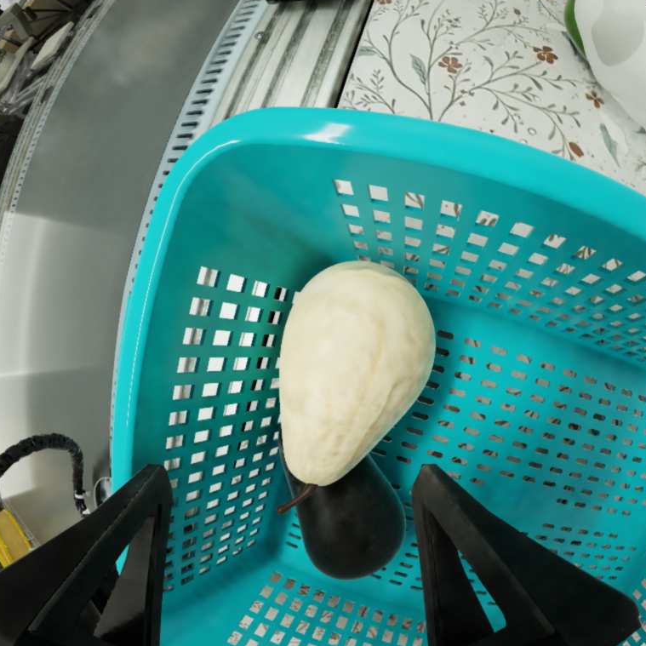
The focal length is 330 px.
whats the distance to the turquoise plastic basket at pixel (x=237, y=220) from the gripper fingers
0.090 m
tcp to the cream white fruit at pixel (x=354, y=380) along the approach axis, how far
0.025 m
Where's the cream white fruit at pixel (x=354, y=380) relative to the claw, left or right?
right
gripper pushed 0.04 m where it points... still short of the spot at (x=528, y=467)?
nope
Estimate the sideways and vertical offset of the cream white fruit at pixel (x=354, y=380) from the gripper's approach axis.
right: 0.021 m / up: 0.024 m
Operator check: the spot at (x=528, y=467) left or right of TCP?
right
